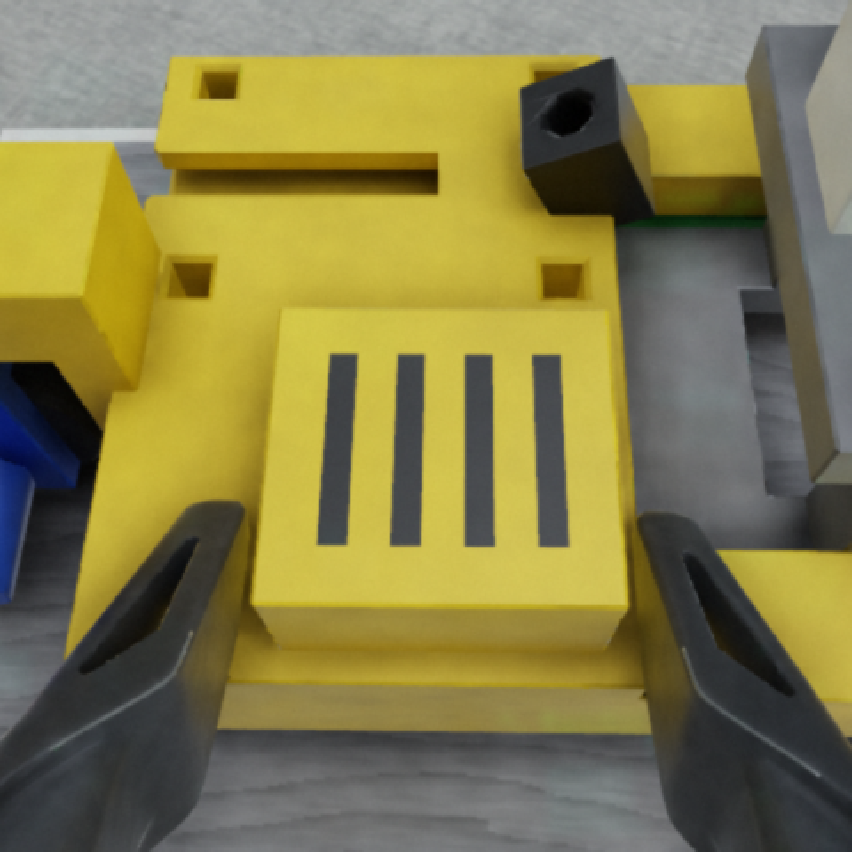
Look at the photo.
Q1. Let me know the depth of the spot at [70, 47]. (Unit: inches)
A1. ~7.4 in.

Q2. what's the side-to-side gap from the fingers to the spot at [70, 47]
(Unit: inches)
A2. 2.8 in to the left.

Q3. Find the depth of the spot at [100, 146]. (Unit: inches)
A3. ~3.8 in.

